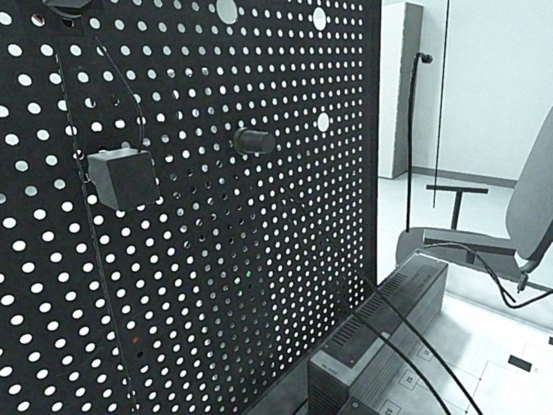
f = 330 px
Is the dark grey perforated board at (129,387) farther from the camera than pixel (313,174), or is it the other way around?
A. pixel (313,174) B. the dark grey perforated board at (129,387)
A. pixel (313,174)
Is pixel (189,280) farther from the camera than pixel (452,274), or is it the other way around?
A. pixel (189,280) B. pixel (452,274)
B. pixel (452,274)
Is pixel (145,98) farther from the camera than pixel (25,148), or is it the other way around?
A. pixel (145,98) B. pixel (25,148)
A. pixel (145,98)
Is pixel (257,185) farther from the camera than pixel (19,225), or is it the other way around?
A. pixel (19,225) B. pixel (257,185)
B. pixel (257,185)
